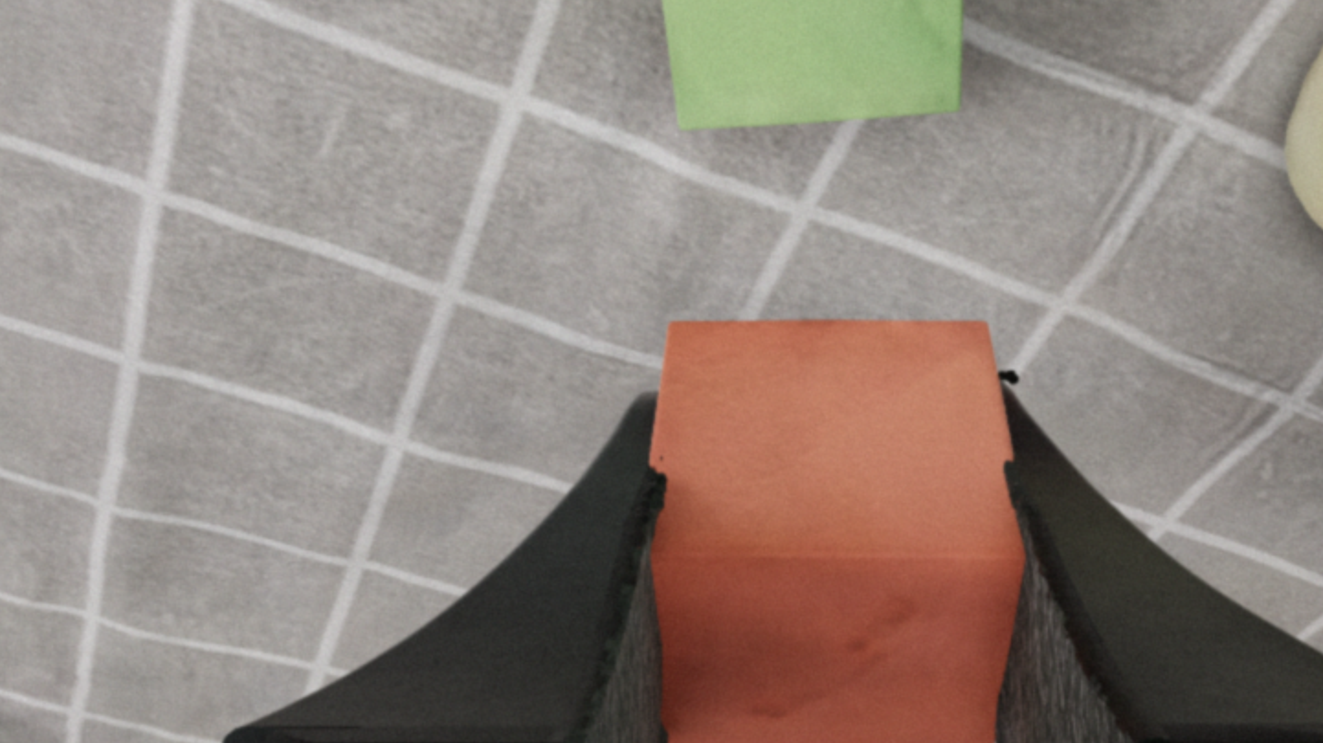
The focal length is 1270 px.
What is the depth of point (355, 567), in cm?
25.9
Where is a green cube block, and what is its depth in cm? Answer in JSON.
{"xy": [795, 11], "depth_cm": 14.6}
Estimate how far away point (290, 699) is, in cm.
28.8
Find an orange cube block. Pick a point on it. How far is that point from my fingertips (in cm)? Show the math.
Where the fingertips would meet: pixel (825, 463), depth ≈ 14.8 cm
Orange cube block: pixel (843, 490), depth ≈ 11.9 cm
Forward = object depth - fingertip depth = 11.9 - 14.8 = -2.9 cm
Right of the fingertips ≈ 0.1 cm
Down from the fingertips ≈ 0.0 cm
Distance = sqrt(forward^2 + right^2 + down^2) = sqrt((-2.9)^2 + 0.1^2 + 0.0^2) = 2.9 cm
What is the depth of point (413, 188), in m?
0.200
